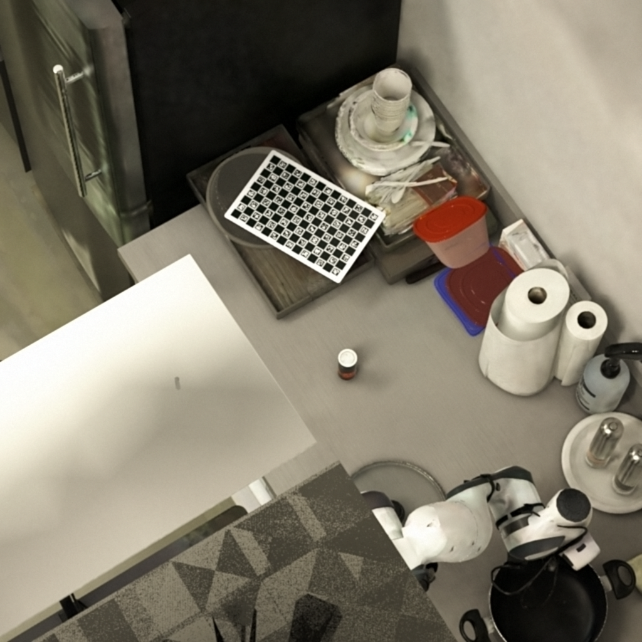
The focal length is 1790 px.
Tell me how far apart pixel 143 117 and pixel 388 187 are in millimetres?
602

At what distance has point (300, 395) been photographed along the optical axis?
393.7 cm

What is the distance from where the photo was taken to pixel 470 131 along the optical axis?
404.2 centimetres

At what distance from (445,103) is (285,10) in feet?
1.776

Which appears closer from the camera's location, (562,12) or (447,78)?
(562,12)

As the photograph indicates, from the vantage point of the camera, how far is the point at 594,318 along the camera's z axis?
3.731 metres

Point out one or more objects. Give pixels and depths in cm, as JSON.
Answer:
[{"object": "tilted container", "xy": [460, 247], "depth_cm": 390.7}, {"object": "checkered marker board", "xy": [327, 241], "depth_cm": 396.3}, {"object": "paper towel roll", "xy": [576, 335], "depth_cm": 370.5}]

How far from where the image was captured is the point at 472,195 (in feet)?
13.388

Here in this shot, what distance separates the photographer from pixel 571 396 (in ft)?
12.958

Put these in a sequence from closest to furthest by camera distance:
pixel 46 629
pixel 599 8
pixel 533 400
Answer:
pixel 599 8
pixel 46 629
pixel 533 400

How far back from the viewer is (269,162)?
4.035 meters

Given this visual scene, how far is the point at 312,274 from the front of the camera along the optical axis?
159.11 inches

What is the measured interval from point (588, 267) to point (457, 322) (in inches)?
13.54

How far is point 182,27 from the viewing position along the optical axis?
3532mm

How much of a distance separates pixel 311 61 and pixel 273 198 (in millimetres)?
314

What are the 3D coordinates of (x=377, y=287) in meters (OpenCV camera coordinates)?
(0.128, -0.076, 4.038)

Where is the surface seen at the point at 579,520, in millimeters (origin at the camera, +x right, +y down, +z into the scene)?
(492, 379, 3409)
